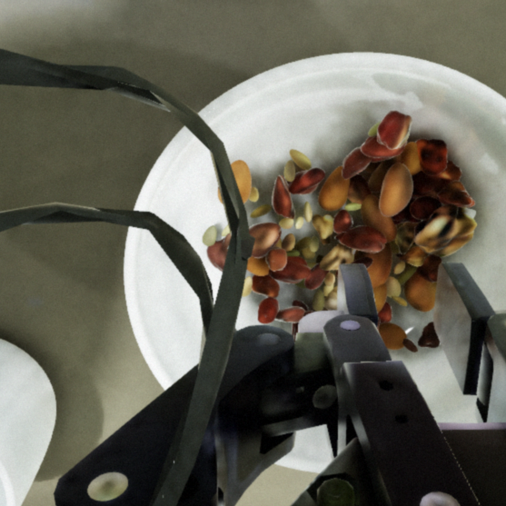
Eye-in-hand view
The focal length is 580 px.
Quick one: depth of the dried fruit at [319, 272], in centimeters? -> 25.3 centimetres.
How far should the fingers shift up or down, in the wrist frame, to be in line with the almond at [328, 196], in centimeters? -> Up 0.8 centimetres.
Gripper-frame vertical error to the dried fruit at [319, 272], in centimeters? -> Down 2.5 centimetres.
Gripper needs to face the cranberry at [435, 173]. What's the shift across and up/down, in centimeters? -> Right 2.7 centimetres, up 1.9 centimetres.
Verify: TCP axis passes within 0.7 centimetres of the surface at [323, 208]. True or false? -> False.
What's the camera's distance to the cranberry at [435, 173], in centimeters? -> 23.5 centimetres.
